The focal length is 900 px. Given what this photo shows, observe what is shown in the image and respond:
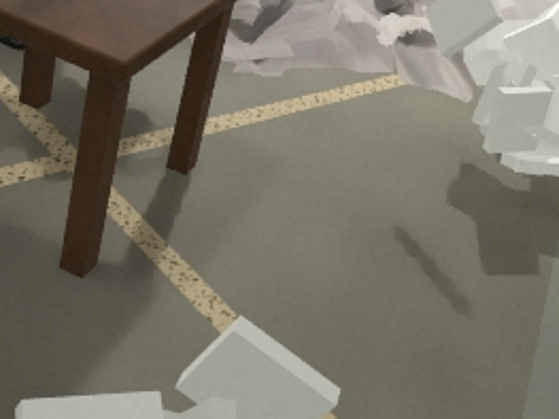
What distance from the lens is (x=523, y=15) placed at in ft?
5.525

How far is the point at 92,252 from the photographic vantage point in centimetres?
102.8

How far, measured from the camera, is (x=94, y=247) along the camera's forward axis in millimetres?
1028

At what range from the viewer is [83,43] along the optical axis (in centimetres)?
87.3

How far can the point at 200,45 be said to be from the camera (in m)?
1.123

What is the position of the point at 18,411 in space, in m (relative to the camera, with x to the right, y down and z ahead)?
(-0.178, 0.137, 0.651)

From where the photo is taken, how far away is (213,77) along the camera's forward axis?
1.162 m

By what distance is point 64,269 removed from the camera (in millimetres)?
1038

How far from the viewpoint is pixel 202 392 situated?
0.729 metres

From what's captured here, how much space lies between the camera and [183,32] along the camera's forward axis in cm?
96.4
